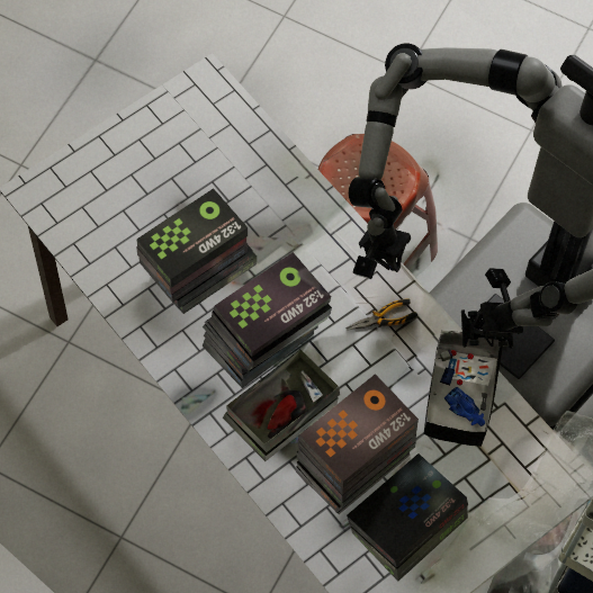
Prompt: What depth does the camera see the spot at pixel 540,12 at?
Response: Around 5.23 m

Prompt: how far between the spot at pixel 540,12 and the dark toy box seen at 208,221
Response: Around 1.74 m

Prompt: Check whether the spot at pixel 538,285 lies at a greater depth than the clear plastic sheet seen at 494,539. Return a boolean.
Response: True

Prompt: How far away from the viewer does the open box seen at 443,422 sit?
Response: Around 3.89 m

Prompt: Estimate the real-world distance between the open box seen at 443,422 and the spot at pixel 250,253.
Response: Around 0.58 m

